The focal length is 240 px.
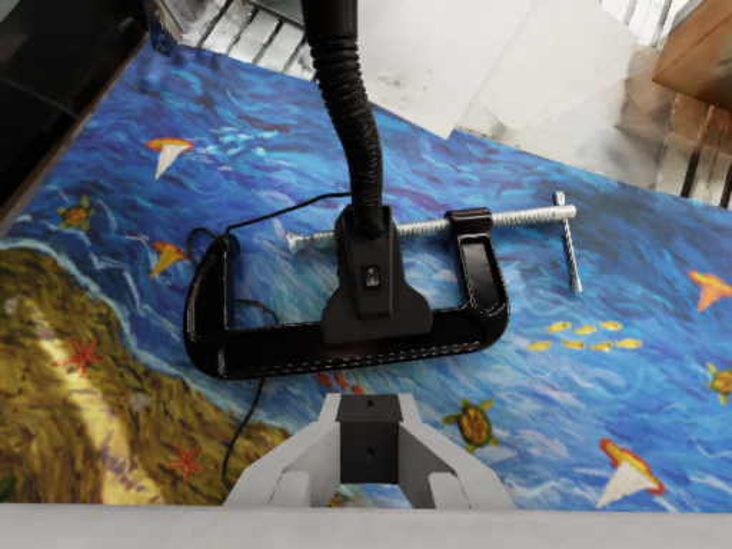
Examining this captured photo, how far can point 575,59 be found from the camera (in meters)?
0.28

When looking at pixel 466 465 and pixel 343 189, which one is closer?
pixel 466 465

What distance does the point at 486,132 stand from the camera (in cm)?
27.2

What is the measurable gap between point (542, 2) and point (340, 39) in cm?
40.1

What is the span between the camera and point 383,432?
65 millimetres

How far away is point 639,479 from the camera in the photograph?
0.21 metres

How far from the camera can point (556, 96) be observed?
27.7cm

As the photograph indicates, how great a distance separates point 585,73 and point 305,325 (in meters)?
0.43

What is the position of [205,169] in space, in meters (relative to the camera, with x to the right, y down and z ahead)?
(-0.186, -0.121, 0.272)

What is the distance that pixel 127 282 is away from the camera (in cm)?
25.2

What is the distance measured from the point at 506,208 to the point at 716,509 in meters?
0.32

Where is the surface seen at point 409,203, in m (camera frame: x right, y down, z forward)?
(0.048, -0.078, 0.261)

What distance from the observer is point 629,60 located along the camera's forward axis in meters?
0.28

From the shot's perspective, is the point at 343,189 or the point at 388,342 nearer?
the point at 388,342

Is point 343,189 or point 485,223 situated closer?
point 485,223

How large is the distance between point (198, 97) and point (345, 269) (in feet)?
0.97

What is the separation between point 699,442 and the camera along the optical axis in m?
0.22
